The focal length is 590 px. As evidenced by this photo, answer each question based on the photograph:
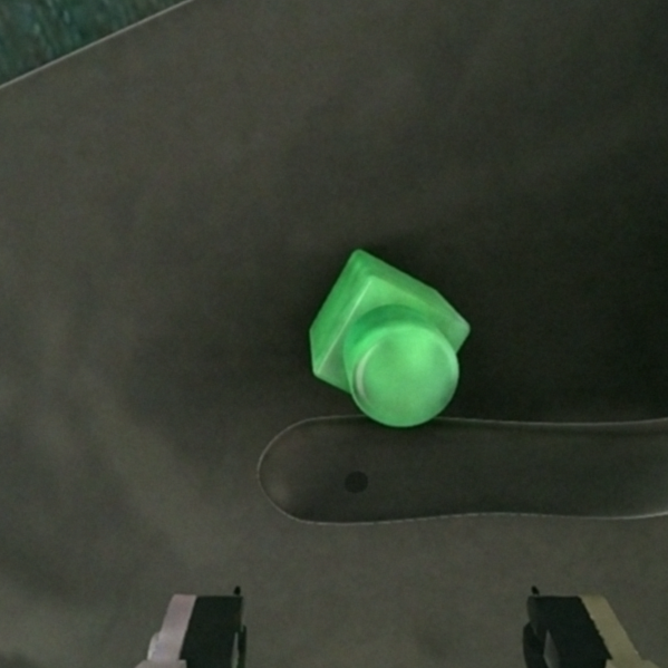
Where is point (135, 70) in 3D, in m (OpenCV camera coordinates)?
(-0.056, -0.074, 0.160)

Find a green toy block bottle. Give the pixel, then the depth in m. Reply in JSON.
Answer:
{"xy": [400, 370], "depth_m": 0.134}

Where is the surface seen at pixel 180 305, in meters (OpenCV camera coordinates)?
(-0.048, -0.009, 0.181)

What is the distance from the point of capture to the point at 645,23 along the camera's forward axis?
0.542 feet

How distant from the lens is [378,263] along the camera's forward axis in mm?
170

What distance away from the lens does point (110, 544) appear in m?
0.206

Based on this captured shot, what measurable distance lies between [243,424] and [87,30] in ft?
2.086

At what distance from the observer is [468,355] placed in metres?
0.193

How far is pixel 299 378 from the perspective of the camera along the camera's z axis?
0.192 metres

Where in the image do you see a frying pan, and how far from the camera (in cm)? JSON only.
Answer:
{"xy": [626, 455], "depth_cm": 15.6}

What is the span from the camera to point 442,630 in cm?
22.8

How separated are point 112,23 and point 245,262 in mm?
613

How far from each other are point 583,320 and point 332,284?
83mm

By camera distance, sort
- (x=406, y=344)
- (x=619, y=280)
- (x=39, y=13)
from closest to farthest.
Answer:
(x=406, y=344)
(x=619, y=280)
(x=39, y=13)

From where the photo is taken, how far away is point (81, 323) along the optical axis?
181 mm

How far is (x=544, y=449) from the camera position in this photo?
155mm

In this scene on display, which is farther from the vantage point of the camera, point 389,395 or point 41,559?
point 41,559

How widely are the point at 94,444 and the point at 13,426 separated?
0.084ft

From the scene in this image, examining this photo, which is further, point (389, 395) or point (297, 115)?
point (297, 115)
